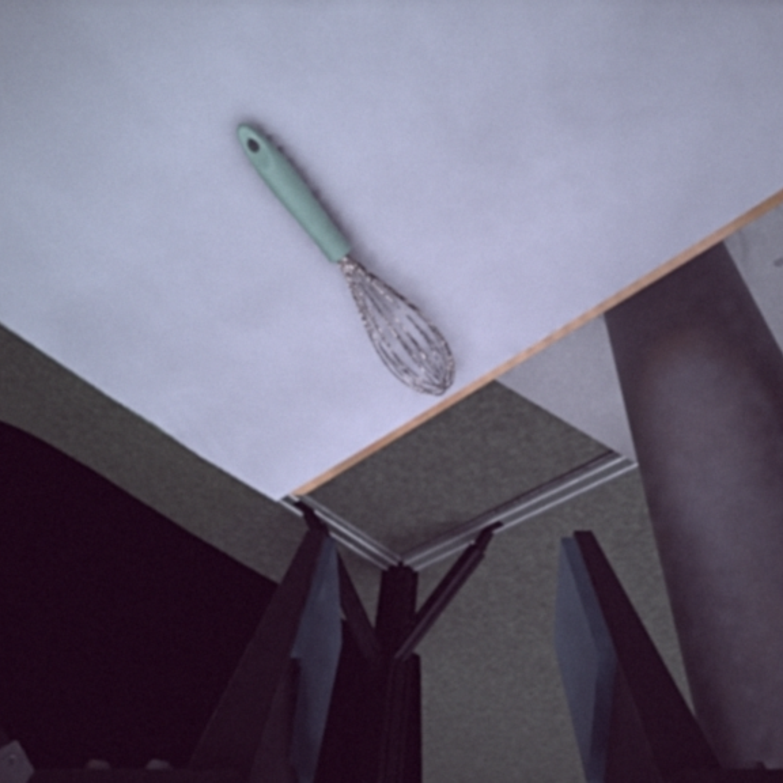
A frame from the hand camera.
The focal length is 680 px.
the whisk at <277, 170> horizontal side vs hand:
left
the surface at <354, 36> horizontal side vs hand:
left
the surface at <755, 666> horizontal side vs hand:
right
